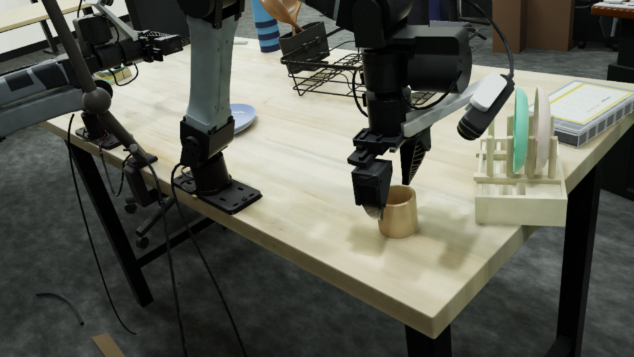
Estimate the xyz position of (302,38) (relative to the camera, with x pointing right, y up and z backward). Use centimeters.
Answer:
(-3.7, 36.0, -134.4)

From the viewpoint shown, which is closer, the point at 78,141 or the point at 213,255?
the point at 78,141

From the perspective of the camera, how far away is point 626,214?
2021mm

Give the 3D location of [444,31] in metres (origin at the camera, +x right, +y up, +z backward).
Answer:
(0.143, 0.164, -0.585)

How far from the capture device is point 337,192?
34.82 inches

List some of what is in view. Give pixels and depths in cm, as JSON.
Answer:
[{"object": "light wooden rack", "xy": [539, 200], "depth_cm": 70.0}, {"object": "black wire rack", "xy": [346, 68], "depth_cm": 115.2}]

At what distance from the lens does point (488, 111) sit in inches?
22.02

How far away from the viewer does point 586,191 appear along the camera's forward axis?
1112 millimetres

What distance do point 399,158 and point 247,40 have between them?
3.674 ft

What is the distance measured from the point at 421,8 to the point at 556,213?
5.507 feet

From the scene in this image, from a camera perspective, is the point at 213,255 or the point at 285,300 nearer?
the point at 285,300

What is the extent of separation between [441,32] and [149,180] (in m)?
0.721

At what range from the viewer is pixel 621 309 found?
64.36 inches

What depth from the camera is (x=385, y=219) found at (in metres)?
0.737

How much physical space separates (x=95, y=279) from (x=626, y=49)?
227.1 cm

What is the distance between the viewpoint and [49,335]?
1975mm

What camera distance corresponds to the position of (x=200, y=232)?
2417mm

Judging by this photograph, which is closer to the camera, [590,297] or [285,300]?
[590,297]
